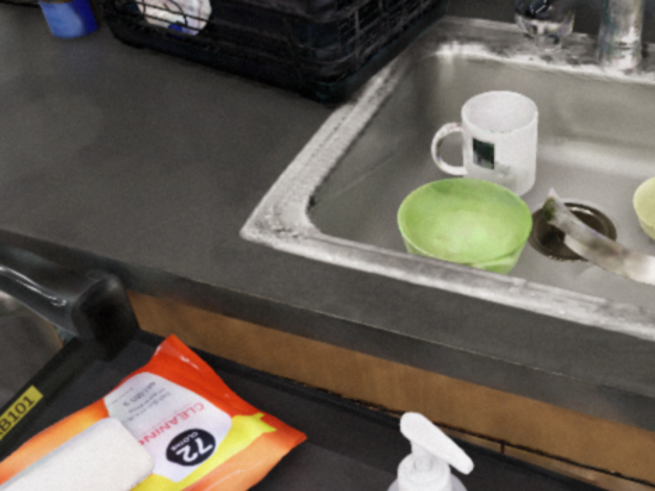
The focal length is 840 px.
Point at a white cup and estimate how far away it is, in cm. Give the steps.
Position in the image: (500, 122)
Opposite edges: (449, 123), (535, 149)
Size in pixels = √((535 − 449)² + (149 − 123)²) = 90 px
Physical size ≈ 10.4 cm
Depth = focal length × physical size ÷ size in pixels = 840 × 10.4 ÷ 90 = 97.1 cm
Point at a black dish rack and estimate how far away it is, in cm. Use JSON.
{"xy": [330, 30], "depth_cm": 90.8}
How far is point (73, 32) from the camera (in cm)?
108.5
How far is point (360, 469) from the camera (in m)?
0.63
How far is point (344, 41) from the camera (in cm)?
102.6
